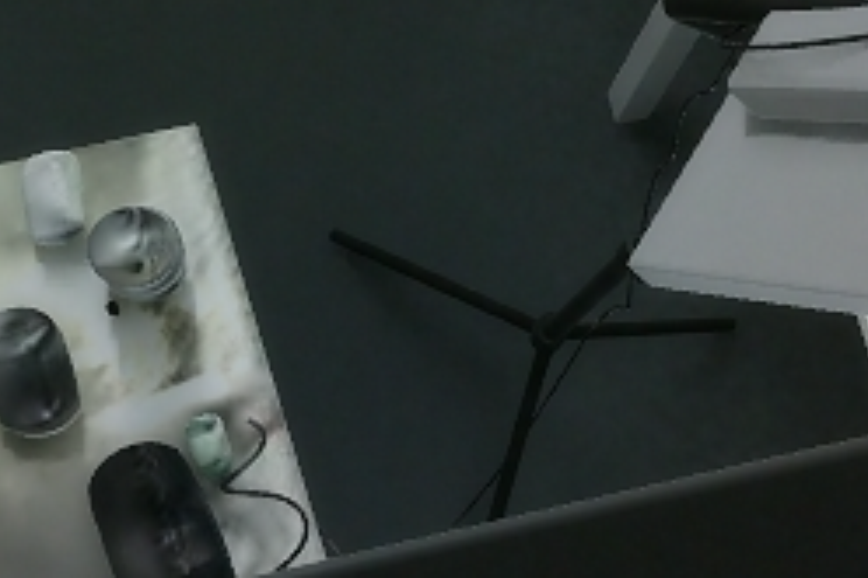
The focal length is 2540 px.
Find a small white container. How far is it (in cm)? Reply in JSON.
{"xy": [61, 183], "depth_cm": 206.8}
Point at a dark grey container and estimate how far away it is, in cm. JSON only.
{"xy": [40, 376], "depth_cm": 200.5}
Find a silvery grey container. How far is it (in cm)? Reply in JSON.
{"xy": [134, 253], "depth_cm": 195.1}
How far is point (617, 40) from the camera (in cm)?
294.5
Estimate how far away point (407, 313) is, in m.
2.84
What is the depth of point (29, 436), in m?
2.04
